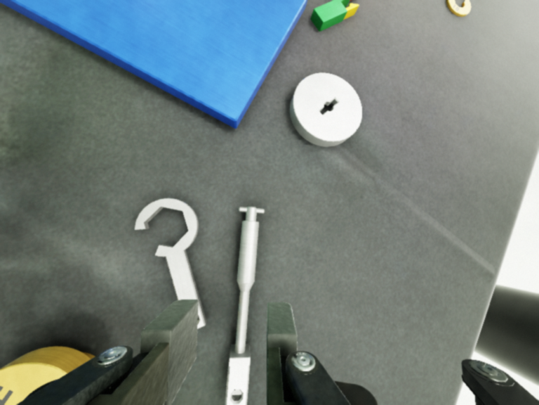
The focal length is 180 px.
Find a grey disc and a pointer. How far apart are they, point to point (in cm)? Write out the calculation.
Grey disc: pixel (337, 121), depth ~ 13.8 cm
Pointer: pixel (323, 17), depth ~ 15.2 cm
Offset across the image ~ 9.1 cm
Depth offset = 15.2 - 13.8 = 1.4 cm
Straight-line distance = sqrt(offset across the image**2 + depth offset**2) = sqrt(9.1**2 + 1.4**2) = 9.2 cm
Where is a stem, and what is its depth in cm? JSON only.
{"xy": [233, 380], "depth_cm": 10.1}
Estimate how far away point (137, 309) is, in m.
0.110
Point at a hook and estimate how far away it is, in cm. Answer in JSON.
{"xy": [177, 275], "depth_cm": 11.1}
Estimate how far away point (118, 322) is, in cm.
10.8
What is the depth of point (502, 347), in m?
0.275
